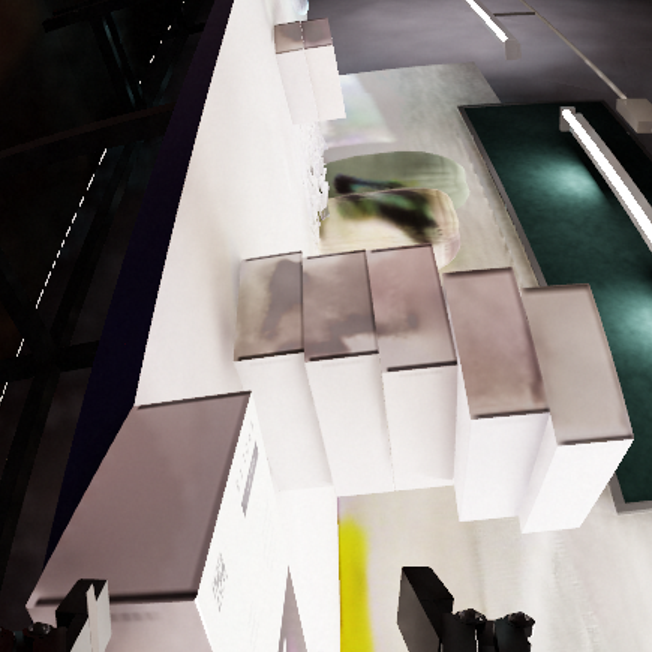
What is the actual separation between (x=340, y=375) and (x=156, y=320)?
6.91 inches

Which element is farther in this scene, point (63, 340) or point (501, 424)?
point (63, 340)

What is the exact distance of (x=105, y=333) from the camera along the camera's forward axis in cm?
30.8

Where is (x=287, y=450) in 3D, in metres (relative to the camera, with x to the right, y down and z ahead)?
(-0.031, 0.099, 0.536)

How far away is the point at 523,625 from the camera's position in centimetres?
12.1

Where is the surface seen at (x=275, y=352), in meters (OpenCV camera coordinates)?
(-0.035, 0.018, 0.468)

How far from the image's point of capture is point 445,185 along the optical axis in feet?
5.189

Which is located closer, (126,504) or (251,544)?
(126,504)

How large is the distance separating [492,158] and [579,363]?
63.62 inches

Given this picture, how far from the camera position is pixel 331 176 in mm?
1615

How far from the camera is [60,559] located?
0.177 m

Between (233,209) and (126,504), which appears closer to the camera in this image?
(126,504)

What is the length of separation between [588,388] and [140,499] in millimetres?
299

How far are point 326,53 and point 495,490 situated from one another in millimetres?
914

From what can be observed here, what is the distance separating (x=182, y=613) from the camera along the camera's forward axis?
15.6cm

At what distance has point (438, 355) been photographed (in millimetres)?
441

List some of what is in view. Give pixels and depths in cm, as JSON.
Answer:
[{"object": "box", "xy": [435, 372], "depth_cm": 43.9}]

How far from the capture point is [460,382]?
1.417ft
